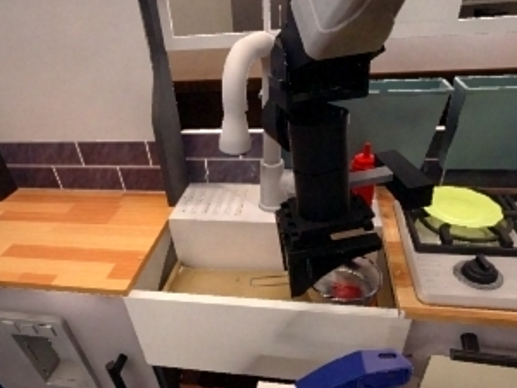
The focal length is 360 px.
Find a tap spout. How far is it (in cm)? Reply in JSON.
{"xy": [236, 73], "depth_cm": 36.8}
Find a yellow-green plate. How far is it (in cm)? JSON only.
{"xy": [467, 200], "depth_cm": 49.1}
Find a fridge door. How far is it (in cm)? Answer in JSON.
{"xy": [87, 352], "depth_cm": 56.7}
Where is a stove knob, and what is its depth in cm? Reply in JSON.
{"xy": [474, 273], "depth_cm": 39.6}
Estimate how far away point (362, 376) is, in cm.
27.3
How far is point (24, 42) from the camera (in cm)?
52.8
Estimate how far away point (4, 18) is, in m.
0.512
